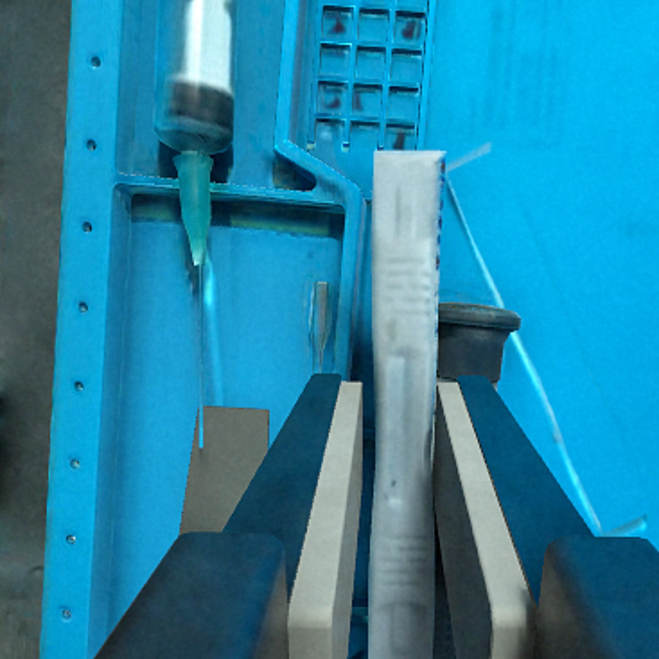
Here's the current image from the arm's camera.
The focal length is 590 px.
the syringe alignment move from the gripper axis: 34 millimeters left and 50 millimeters up
gripper approach distance the syringe: 31 millimeters
